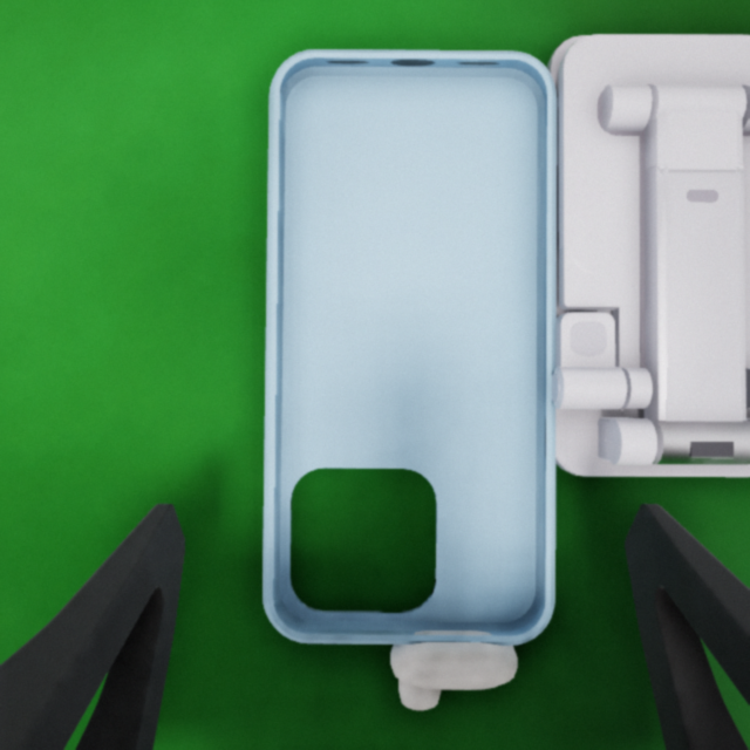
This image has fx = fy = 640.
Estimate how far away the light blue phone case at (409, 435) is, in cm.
16.5
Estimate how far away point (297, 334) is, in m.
0.17
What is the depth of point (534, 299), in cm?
17.0
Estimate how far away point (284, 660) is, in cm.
17.0
